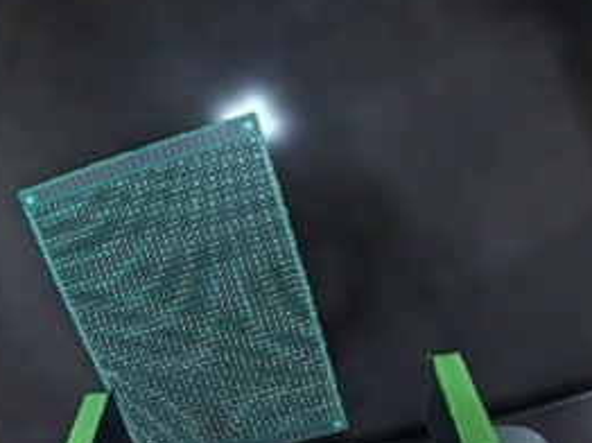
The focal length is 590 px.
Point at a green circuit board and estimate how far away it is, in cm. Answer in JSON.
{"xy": [186, 272], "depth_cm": 18.9}
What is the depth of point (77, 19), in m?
0.16
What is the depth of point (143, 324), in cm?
19.6
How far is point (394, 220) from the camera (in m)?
0.18
